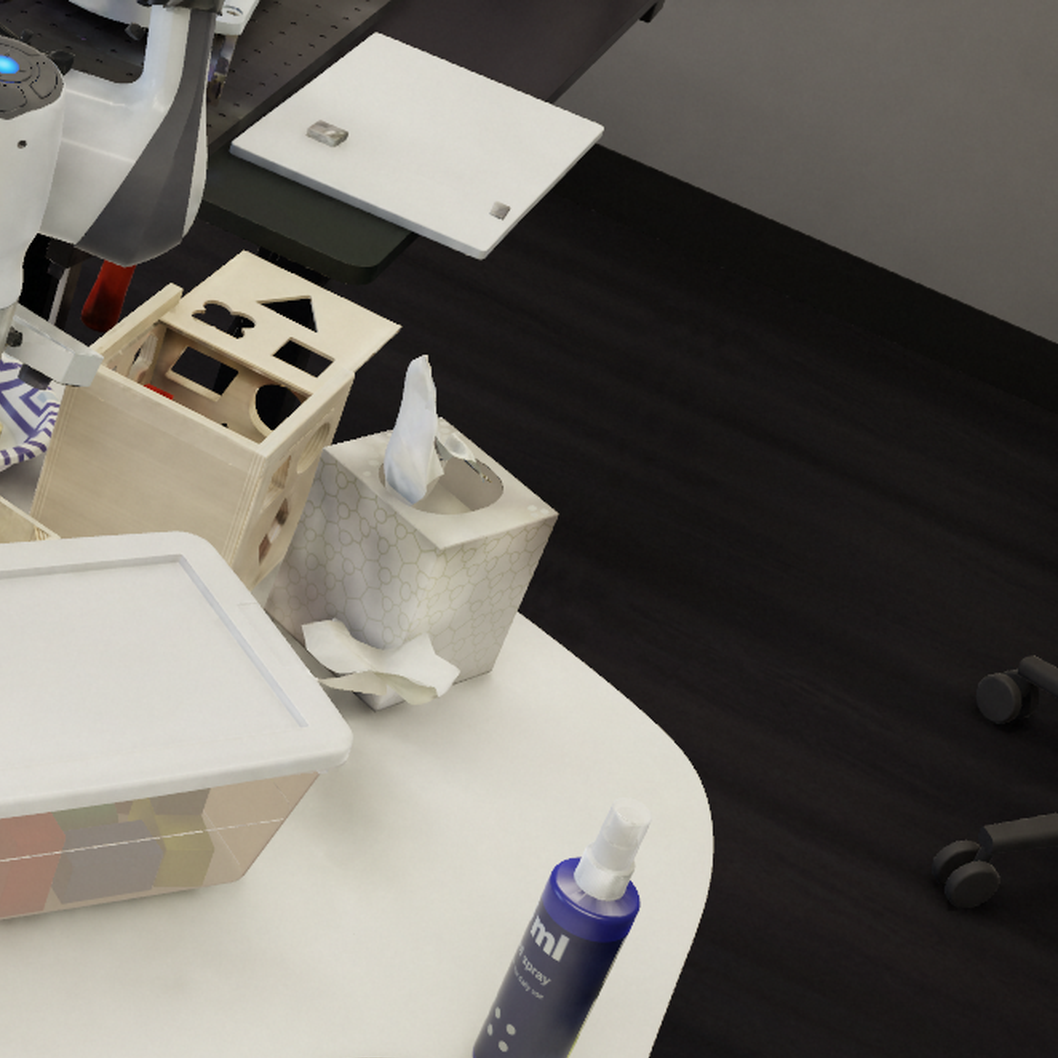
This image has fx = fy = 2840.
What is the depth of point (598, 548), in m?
3.487
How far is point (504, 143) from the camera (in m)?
2.157
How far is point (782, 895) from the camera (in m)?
3.026
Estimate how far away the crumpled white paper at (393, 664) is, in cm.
179.4
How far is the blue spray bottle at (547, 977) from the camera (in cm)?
148.0
